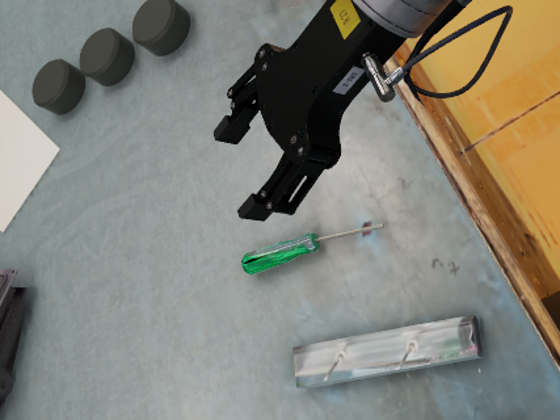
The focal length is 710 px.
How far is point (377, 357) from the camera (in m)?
0.576
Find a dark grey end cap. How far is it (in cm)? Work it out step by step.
Pixel: (108, 64)
Endpoints: (93, 80), (121, 34)
Apparent size = √((121 - 93)² + (80 - 34)²) = 54 px
Actual size ≈ 6.6 cm
Depth = focal length × actual size / apparent size = 710 × 6.6 / 54 = 86.8 cm
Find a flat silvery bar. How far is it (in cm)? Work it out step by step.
Pixel: (413, 339)
Endpoints: (383, 330), (391, 373)
Apparent size = √((391 - 383)² + (373 - 330)²) = 44 px
Actual size ≈ 3.4 cm
Depth = focal length × actual size / apparent size = 710 × 3.4 / 44 = 54.9 cm
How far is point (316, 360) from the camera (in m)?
0.604
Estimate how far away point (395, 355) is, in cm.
56.8
